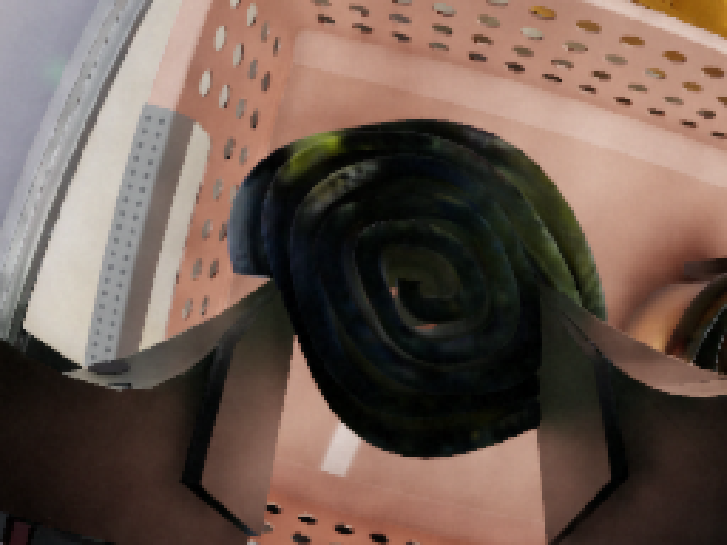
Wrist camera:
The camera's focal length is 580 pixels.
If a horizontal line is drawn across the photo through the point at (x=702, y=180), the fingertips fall below it.
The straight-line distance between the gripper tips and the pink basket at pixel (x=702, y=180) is 0.159m.
